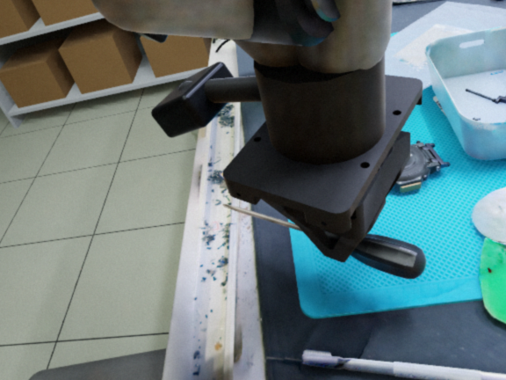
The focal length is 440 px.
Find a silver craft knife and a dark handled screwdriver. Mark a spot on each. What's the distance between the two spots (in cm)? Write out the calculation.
Silver craft knife: at (453, 375), depth: about 23.1 cm
Dark handled screwdriver: at (398, 262), depth: about 24.9 cm
Gap in the image plane: about 5.8 cm
Depth gap = 24.9 - 23.1 = 1.8 cm
Total distance = sqrt(gap in the image plane^2 + depth gap^2) = sqrt(5.8^2 + 1.8^2) = 6.1 cm
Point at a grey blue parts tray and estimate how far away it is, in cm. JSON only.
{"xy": [503, 65], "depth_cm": 40.8}
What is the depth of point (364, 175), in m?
0.193
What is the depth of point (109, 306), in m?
1.299
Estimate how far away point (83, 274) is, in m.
1.426
